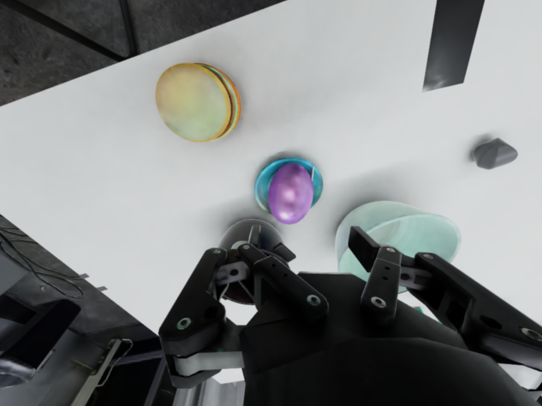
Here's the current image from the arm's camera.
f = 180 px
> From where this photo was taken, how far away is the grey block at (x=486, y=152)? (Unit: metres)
0.231 meters
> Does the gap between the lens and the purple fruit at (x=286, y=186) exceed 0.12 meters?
Yes
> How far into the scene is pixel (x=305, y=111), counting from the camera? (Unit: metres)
0.215 meters
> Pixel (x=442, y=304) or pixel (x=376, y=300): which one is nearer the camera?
Pixel (x=376, y=300)
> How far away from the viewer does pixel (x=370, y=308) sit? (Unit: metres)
0.067 meters
